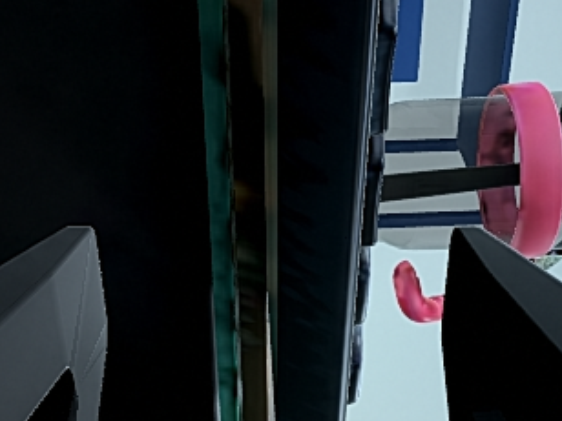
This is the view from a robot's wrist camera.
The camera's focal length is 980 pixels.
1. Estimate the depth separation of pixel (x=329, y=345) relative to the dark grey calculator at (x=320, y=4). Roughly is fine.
4cm.
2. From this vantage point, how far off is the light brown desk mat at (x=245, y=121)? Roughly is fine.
18cm.
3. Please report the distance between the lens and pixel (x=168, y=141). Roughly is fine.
16cm.
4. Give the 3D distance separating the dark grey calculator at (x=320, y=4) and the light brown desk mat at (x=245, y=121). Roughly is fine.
7cm.
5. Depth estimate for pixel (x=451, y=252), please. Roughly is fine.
10cm.
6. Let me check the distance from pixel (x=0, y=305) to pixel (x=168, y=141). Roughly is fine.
9cm.
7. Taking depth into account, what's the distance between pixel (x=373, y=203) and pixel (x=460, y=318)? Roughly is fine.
5cm.
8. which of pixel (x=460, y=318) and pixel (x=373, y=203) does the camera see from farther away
Pixel (x=373, y=203).
